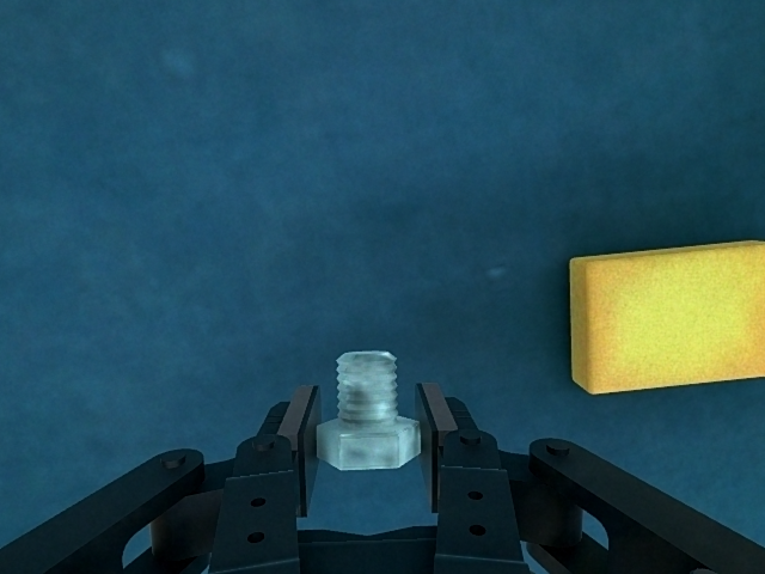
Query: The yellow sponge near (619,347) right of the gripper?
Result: yes
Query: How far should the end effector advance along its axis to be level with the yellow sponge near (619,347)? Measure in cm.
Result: 8.2 centimetres
